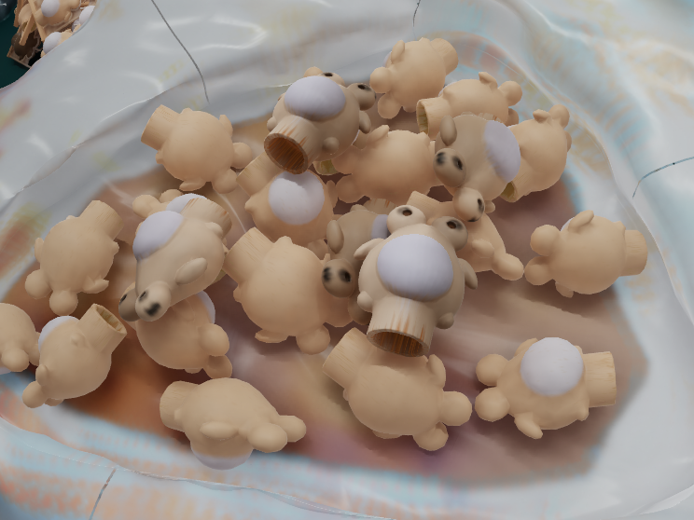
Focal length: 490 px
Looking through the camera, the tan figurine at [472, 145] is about 14.6cm away.
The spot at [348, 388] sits 14.3cm from the camera.
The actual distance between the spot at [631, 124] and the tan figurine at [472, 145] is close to 7.4cm.
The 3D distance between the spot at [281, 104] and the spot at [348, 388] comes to 9.6cm.
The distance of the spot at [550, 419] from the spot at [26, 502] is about 16.6cm.
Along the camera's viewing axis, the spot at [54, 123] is 19.3cm out.
